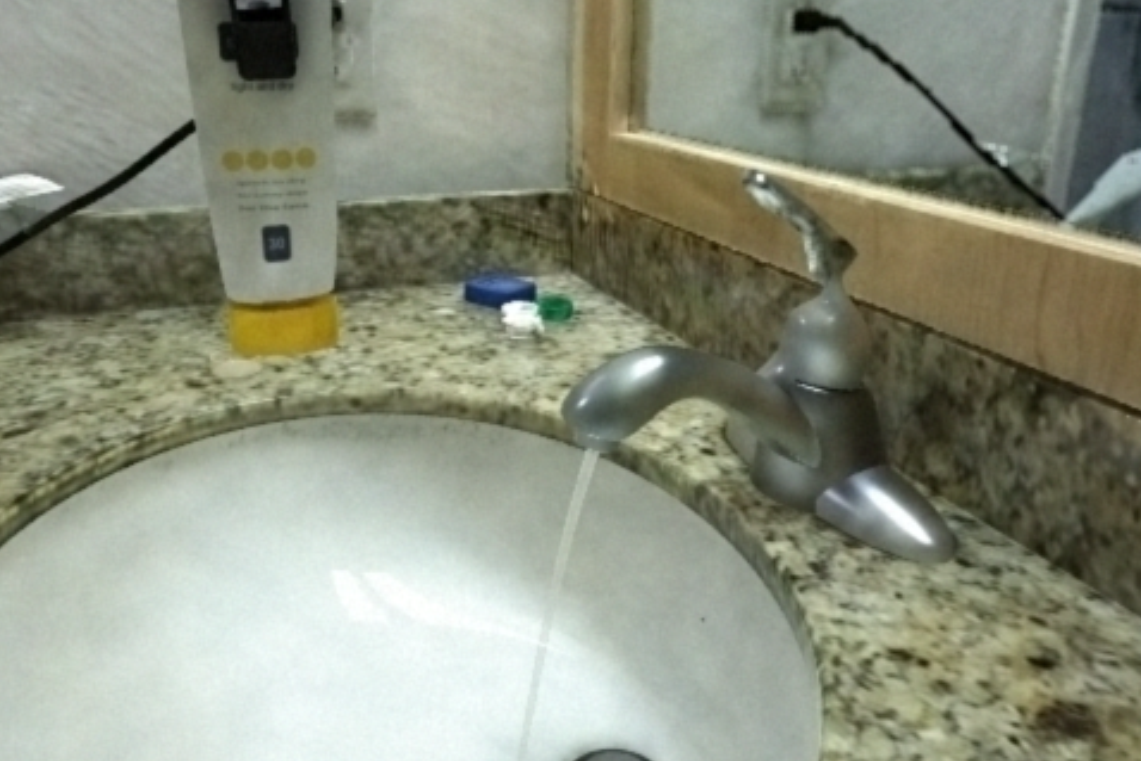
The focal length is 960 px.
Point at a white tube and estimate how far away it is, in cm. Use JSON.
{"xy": [237, 130], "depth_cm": 37.8}
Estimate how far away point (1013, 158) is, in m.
0.433
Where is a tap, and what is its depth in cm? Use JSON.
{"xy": [865, 497], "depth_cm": 44.0}
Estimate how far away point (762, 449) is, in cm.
47.5
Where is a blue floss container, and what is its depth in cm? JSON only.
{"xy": [526, 292], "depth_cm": 78.2}
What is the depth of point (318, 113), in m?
0.387
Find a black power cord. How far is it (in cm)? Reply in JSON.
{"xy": [113, 187], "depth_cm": 67.1}
